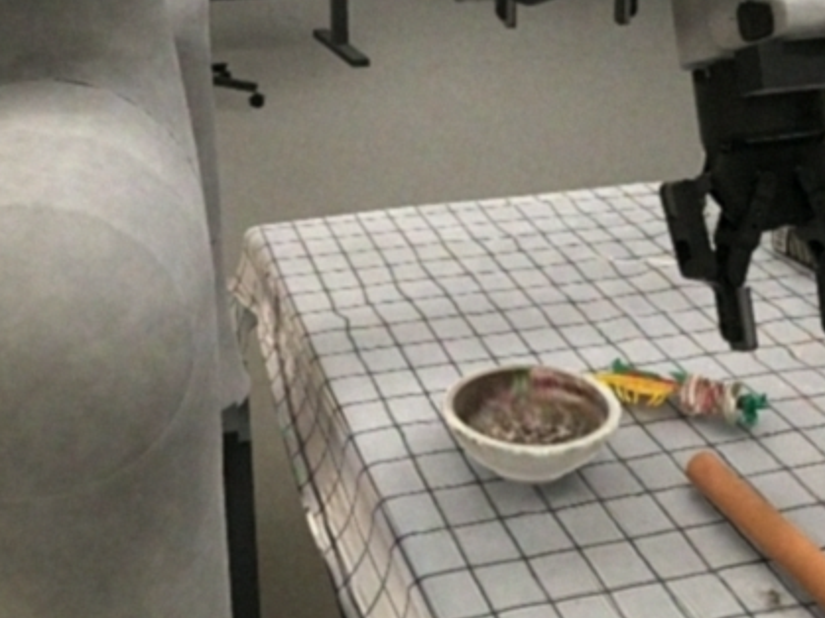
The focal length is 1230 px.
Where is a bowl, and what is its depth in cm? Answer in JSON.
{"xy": [487, 386], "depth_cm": 96.6}
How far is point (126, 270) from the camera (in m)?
0.34
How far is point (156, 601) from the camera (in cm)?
44.9
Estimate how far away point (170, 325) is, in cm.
35.0
